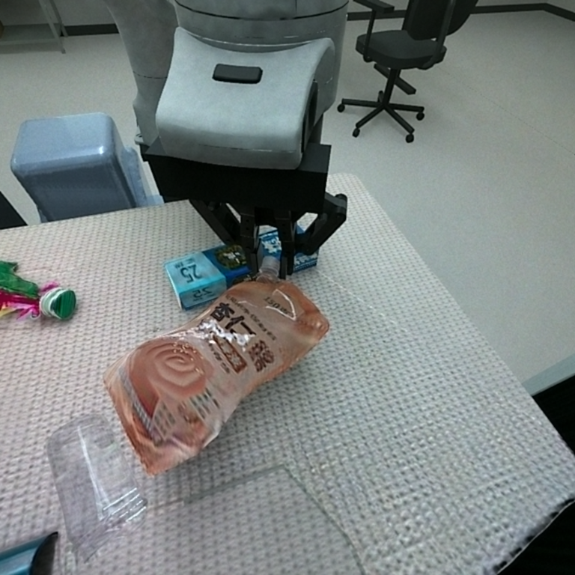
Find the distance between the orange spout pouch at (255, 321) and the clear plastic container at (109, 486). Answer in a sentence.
The Euclidean distance from the orange spout pouch at (255, 321) to the clear plastic container at (109, 486) measures 198 mm.
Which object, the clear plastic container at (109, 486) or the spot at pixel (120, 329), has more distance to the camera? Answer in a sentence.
Looking at the clear plastic container at (109, 486) and the spot at pixel (120, 329), the one further back is the spot at pixel (120, 329).
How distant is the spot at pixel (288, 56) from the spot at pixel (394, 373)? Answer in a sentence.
The straight-line distance between the spot at pixel (394, 373) and the spot at pixel (288, 56) is 377 mm.
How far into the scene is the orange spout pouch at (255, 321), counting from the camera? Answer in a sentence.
The depth of the orange spout pouch at (255, 321) is 284 mm.
